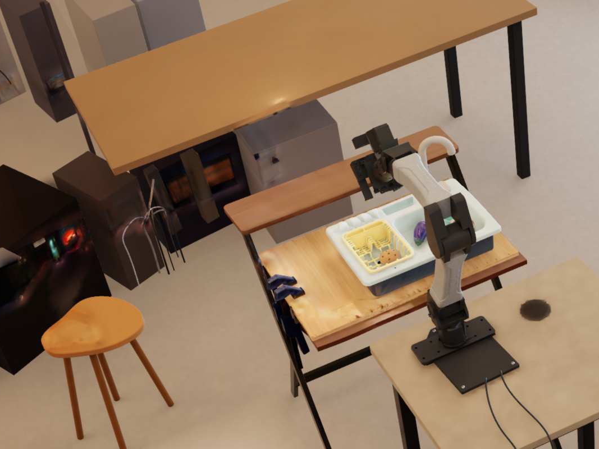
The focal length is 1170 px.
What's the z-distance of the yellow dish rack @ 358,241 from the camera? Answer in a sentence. Its depth is about 10.0 ft.
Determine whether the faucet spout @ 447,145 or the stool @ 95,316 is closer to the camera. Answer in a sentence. That's the faucet spout.
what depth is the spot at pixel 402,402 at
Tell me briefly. Looks like 9.5 ft.
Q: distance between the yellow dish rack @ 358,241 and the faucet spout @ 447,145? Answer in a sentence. I'd say 1.1 ft.
